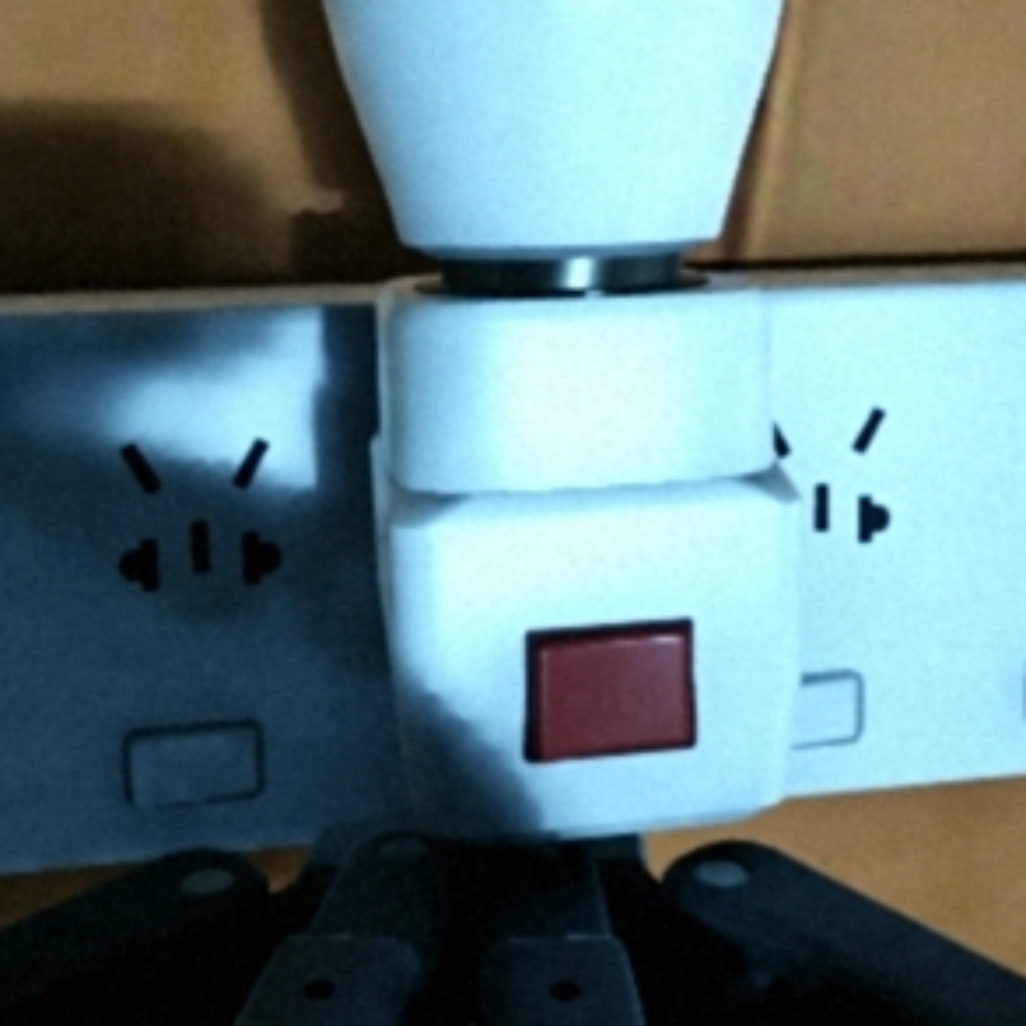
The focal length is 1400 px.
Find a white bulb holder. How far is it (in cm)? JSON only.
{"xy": [618, 663], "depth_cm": 12.9}
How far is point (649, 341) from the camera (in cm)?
13.0
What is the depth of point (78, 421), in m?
0.174
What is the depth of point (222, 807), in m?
0.183
